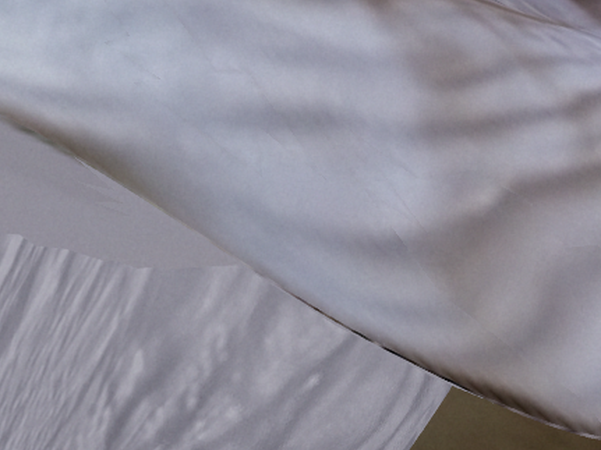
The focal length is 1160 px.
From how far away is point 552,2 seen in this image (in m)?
0.391

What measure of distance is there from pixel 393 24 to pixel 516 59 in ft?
0.132

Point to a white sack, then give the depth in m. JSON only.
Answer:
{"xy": [221, 275], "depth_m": 0.398}

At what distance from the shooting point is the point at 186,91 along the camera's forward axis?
264 mm

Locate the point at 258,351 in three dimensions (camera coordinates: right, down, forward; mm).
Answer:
(-15, 46, 421)

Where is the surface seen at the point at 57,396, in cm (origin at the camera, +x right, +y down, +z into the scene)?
(-8.1, 5.7, 38.5)

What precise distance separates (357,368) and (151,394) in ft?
0.265

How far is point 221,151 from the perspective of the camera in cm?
26.7

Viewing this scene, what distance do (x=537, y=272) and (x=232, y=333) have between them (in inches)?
5.55

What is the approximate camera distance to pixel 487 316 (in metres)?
0.298

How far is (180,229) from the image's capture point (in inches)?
10.51

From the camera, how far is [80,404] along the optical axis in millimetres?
393

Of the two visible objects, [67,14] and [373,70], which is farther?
[373,70]

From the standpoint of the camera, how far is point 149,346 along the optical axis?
0.404 metres

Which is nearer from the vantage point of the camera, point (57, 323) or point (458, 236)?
point (458, 236)

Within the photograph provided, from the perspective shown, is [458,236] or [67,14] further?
[458,236]

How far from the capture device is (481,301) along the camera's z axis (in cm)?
29.7

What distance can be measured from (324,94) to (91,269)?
5.00 inches
